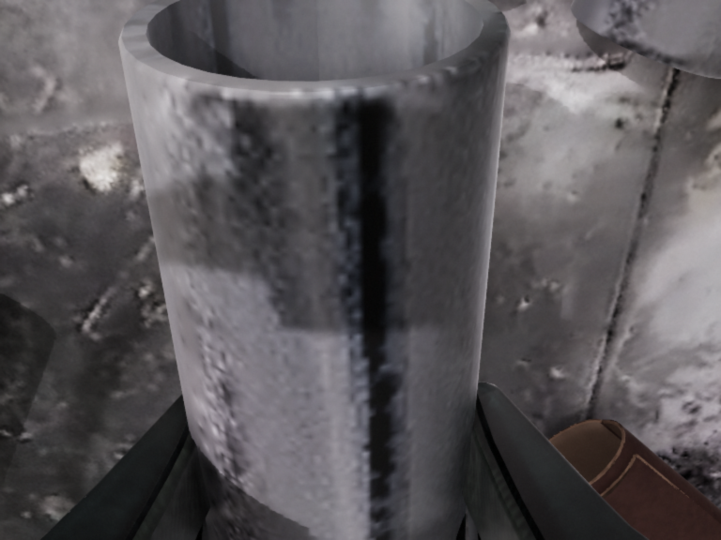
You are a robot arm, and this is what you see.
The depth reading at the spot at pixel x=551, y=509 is 3 inches.
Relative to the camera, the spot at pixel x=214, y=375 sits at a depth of 3 inches.
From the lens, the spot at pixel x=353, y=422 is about 3 inches away.
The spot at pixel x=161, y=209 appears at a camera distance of 3 inches.
